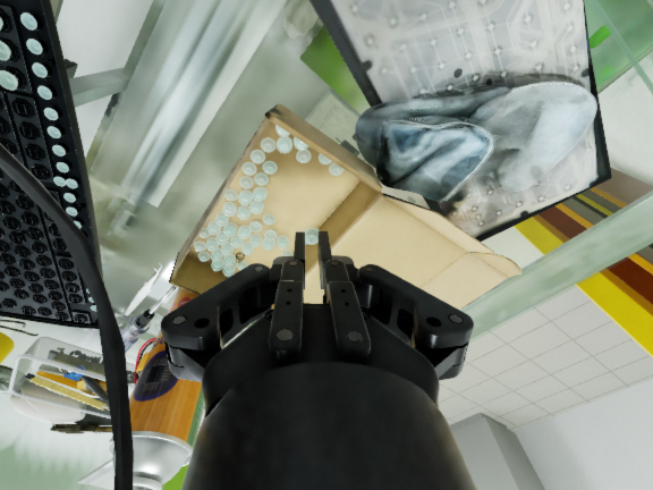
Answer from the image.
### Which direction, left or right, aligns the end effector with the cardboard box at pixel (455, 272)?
right

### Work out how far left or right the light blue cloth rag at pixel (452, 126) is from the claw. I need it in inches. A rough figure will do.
4in to the right

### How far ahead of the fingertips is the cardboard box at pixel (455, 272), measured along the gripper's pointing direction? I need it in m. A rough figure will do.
around 0.05m

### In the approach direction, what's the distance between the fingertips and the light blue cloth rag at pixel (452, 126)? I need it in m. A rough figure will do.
around 0.04m

